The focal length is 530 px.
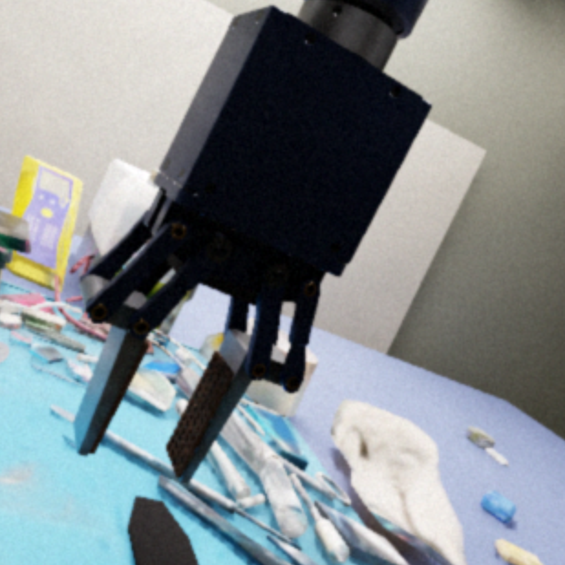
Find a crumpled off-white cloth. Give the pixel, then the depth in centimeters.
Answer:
(381, 478), 44.3 centimeters

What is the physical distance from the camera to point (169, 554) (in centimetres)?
27.1

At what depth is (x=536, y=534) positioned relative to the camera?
59.0 cm

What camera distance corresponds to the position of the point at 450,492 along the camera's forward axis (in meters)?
0.574

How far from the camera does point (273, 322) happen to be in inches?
9.18

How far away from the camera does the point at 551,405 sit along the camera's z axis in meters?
1.281

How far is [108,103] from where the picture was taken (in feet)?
2.332

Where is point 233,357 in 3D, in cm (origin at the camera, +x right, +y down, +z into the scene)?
(-2.5, 3.1, 24.6)

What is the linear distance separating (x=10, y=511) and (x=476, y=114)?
0.962 m

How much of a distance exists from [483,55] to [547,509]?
683 millimetres

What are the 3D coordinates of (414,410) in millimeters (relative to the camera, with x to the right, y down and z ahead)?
(155, 154, 788)

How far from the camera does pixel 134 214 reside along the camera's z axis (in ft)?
1.576

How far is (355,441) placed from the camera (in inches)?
19.25

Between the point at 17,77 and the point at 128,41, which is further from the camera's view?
the point at 128,41

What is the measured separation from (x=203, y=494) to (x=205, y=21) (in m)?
0.651

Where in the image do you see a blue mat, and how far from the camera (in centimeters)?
(15, 520), 23.6 centimeters

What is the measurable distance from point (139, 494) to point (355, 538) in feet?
0.462
